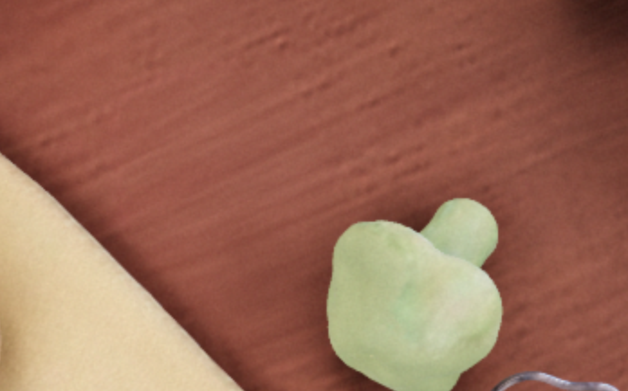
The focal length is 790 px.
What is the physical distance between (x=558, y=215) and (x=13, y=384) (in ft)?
0.37

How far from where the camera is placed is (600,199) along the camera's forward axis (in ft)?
0.54

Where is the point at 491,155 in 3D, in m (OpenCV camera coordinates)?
(0.038, -0.009, 0.167)

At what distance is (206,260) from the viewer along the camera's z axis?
163mm

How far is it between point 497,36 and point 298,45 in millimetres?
43

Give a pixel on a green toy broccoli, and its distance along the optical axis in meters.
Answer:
(378,310), 0.131 meters

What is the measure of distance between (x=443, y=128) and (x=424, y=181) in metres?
0.01

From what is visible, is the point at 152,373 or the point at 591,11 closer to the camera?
the point at 152,373

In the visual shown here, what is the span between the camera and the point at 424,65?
16.9 cm

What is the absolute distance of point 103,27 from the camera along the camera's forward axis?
0.556 ft

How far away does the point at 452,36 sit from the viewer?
0.559 ft

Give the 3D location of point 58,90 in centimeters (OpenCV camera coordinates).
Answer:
(-5.0, -2.0, 16.7)

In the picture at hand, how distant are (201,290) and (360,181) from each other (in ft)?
0.13

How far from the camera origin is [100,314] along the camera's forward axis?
0.496 ft

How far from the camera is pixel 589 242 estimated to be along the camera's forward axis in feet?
0.54

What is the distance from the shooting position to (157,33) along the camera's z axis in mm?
170
